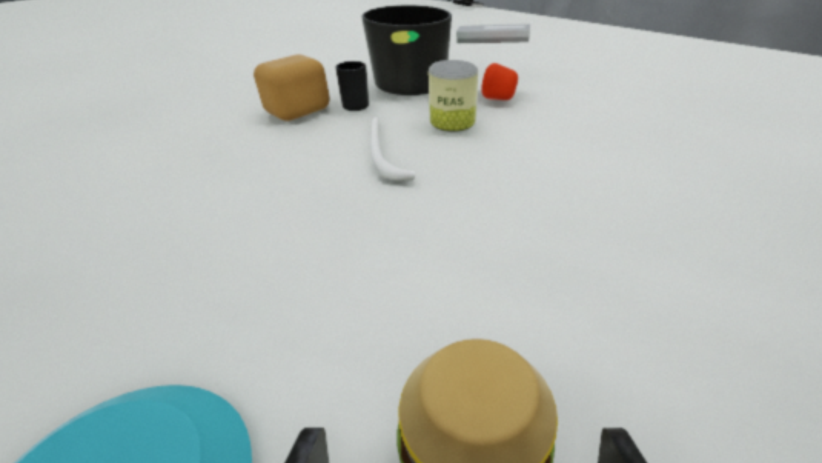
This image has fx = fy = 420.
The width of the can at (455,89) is forty-four millimetres.
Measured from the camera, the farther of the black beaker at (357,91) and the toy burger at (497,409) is the black beaker.
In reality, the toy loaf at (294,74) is sixty-four millimetres wide.
